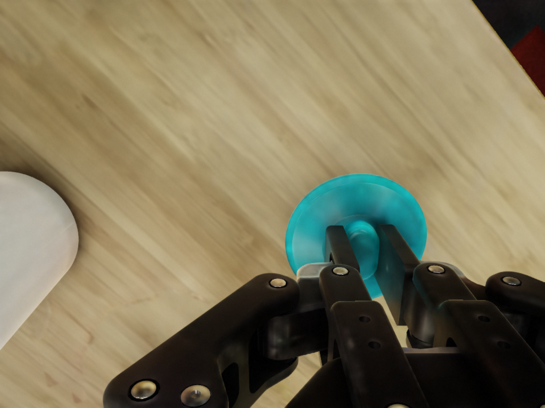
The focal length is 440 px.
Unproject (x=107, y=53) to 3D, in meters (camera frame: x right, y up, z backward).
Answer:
(-0.075, 0.068, -0.200)

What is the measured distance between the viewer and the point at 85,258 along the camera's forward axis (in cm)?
23.2

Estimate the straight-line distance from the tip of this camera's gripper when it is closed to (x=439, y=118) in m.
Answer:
0.081

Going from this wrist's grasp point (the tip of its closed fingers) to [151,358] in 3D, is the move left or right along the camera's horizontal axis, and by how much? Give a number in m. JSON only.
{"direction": "left", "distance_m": 0.059}

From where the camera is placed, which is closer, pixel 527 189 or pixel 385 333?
pixel 385 333

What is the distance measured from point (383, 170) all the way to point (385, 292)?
0.251ft

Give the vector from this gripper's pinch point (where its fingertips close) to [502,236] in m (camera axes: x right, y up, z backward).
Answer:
(0.084, 0.001, -0.053)

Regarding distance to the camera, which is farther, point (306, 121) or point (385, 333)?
point (306, 121)

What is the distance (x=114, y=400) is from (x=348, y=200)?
0.111m

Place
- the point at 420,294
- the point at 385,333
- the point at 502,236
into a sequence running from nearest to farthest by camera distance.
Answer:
1. the point at 385,333
2. the point at 420,294
3. the point at 502,236

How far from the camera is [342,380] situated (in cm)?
8.8

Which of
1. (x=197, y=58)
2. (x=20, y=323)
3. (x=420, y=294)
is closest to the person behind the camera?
(x=420, y=294)

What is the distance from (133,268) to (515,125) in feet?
0.664

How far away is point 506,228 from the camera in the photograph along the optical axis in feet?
0.734

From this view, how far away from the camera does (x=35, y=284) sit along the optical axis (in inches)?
7.19

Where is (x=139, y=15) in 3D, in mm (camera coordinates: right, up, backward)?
(-59, 84, -195)

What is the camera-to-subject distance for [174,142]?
212 mm

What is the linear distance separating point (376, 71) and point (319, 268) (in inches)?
4.19

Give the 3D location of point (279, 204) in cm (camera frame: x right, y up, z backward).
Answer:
(0.4, 0.0, -22.2)

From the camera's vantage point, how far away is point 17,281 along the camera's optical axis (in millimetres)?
168

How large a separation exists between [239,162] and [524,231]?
0.487 ft

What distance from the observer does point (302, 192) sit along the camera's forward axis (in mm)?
219

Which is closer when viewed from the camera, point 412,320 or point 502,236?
point 412,320

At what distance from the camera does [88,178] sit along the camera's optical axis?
0.219 meters

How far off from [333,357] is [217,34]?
151 millimetres

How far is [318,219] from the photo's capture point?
17.1 centimetres

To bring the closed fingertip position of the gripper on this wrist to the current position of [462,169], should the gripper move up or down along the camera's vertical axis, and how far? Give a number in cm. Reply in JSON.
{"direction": "up", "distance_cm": 3.4}
